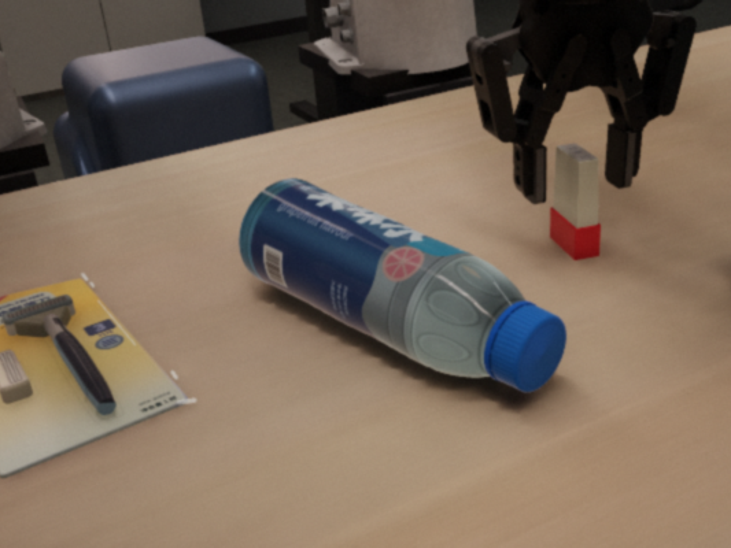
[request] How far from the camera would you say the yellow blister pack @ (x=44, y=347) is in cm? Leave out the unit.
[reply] 49.8
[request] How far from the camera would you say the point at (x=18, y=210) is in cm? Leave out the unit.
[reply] 70.2
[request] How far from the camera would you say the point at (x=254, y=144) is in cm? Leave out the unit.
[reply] 80.3
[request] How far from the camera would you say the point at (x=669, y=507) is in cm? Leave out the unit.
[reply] 34.7
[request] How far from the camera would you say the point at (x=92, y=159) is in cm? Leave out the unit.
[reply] 100.8
